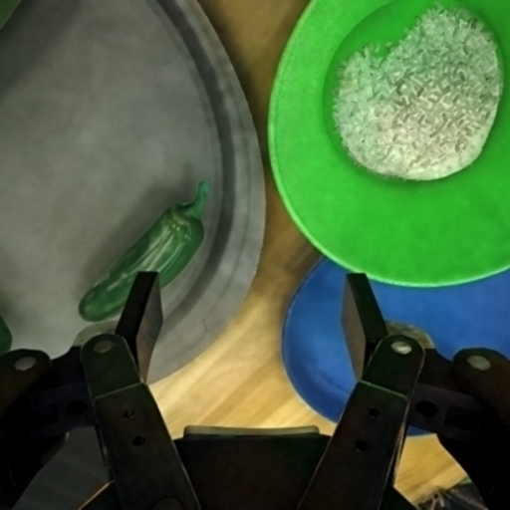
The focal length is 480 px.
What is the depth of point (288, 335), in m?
0.33
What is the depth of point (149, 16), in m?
0.24
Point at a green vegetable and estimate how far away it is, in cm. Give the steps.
Location: (150, 250)
Edge pixels: (135, 241), (174, 279)
Span in pixels = √((174 − 135)² + (279 − 241)²) = 54 px
Actual span ≈ 3.1 cm
Depth = focal length × actual span ÷ span in pixels = 480 × 3.1 ÷ 54 = 27.6 cm
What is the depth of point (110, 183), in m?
0.28
